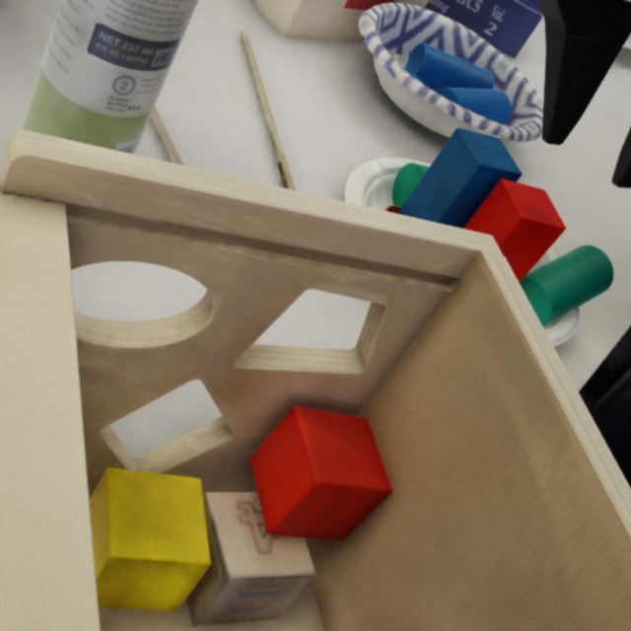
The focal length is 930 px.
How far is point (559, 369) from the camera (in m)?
0.236
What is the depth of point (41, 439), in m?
0.166
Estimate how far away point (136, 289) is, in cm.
40.2
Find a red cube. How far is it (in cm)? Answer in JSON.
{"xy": [294, 473], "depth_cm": 27.7}
